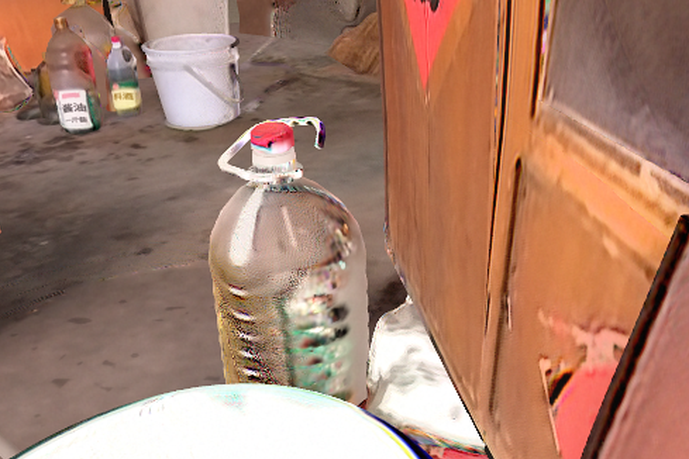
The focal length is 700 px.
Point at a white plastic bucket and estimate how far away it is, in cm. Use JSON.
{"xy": [212, 64], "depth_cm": 178.5}
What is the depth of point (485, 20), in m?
0.398
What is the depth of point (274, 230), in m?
0.688
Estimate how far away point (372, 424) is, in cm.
55.5
